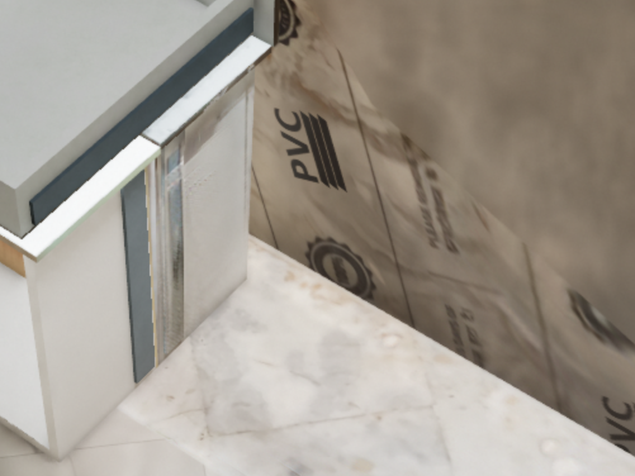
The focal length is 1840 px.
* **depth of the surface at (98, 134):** 2.31 meters
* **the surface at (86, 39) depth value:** 2.51 meters
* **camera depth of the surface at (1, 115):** 2.41 meters
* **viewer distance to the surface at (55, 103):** 2.43 meters
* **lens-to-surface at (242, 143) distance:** 2.64 meters
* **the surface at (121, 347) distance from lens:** 2.63 meters
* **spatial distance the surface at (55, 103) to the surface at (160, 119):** 0.14 meters
